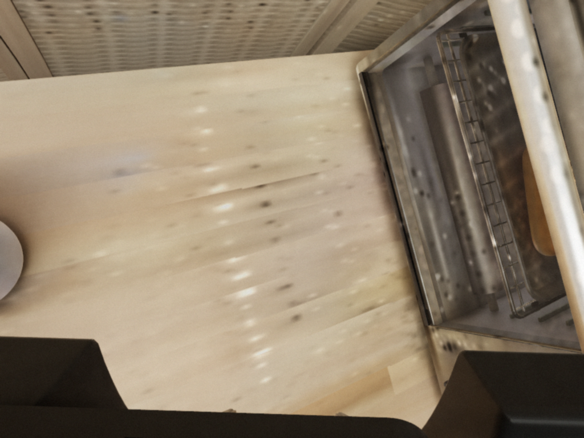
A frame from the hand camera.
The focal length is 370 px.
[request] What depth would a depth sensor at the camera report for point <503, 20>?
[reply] About 235 mm
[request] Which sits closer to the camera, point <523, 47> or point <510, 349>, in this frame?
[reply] Point <523, 47>
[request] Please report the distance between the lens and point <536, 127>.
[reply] About 233 mm
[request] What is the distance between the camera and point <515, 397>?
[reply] About 40 mm
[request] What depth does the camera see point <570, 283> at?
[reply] About 235 mm
